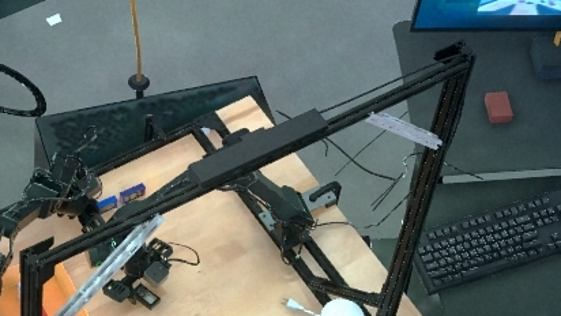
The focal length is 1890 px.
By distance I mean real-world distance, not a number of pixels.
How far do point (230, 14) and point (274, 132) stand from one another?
8.851 ft

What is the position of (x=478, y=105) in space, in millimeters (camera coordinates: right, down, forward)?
(465, -123, 4442)

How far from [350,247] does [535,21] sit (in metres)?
0.681

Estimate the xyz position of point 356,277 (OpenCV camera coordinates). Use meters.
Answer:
(0.171, 0.270, 4.285)

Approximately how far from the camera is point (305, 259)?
14.098 feet

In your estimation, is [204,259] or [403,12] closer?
[204,259]

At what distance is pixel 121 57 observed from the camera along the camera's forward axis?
5.645 meters

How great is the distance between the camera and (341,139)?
5559mm

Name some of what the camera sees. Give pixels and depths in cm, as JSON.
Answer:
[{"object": "keyboard", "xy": [441, 264], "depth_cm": 424.9}, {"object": "small box", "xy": [501, 101], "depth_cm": 441.7}, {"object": "dark blue digital timer", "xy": [128, 194], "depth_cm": 430.4}]

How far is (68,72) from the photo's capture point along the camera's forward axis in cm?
559.0

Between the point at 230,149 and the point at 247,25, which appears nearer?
the point at 230,149

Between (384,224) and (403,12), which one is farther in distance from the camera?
(403,12)

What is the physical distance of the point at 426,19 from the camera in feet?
14.268

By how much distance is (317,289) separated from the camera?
4.210 meters

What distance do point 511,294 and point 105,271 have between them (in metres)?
1.439

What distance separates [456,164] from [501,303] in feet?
1.111

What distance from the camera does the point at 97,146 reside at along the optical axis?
15.602ft

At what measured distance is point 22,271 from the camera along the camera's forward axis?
2977 millimetres
